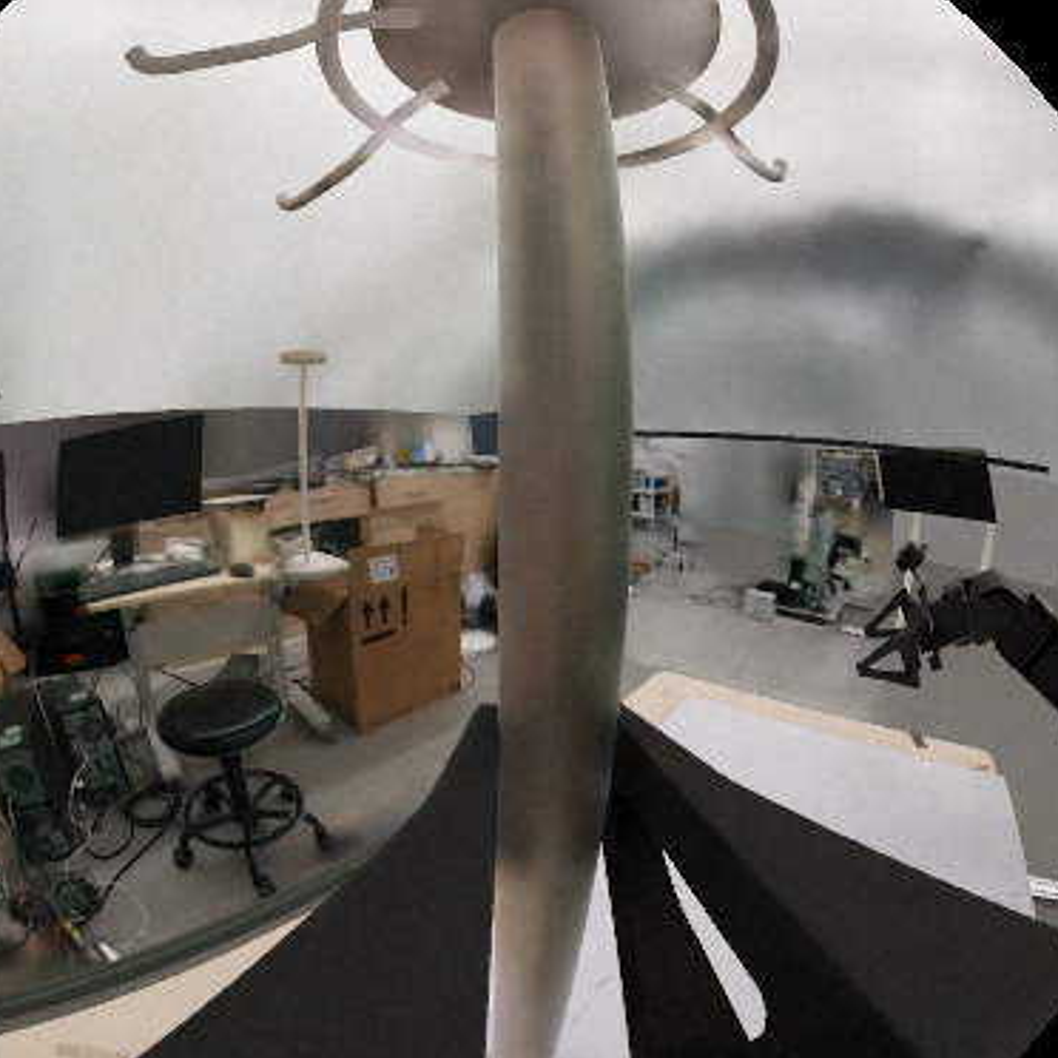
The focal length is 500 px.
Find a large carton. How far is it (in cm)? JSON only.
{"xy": [373, 647], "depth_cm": 167.6}
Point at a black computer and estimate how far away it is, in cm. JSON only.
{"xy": [15, 726], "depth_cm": 86.3}
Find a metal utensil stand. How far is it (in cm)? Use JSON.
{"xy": [479, 1], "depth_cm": 4.2}
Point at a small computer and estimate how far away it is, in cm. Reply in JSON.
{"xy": [63, 709], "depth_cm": 103.0}
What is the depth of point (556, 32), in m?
0.045
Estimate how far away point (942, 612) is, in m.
0.386
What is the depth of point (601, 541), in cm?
5.9
